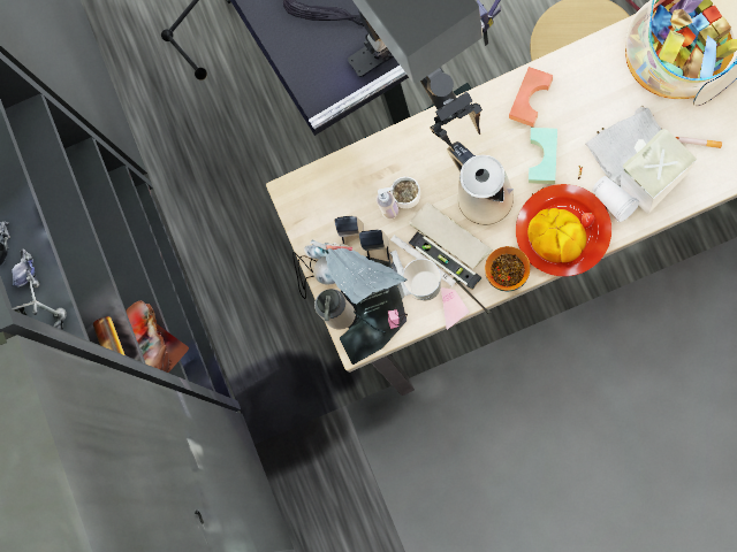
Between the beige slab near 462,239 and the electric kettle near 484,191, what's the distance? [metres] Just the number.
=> 0.23
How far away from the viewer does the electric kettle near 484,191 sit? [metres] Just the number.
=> 3.34
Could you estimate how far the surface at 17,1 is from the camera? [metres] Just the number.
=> 3.89
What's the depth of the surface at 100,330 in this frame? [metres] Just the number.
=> 3.48
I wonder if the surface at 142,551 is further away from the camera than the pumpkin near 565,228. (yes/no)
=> no
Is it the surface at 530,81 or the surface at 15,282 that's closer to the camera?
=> surface at 15,282
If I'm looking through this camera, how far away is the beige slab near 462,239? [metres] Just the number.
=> 3.53
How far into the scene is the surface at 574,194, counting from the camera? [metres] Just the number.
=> 3.51
